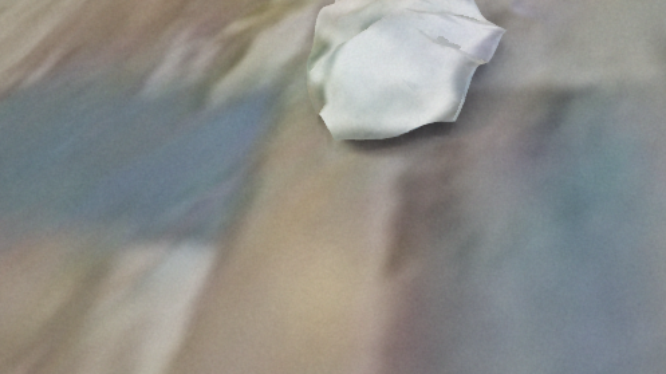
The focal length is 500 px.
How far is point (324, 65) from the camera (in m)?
0.224
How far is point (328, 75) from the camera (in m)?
0.222
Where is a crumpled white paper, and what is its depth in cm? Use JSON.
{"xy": [373, 75], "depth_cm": 20.9}
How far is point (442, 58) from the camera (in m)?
0.217
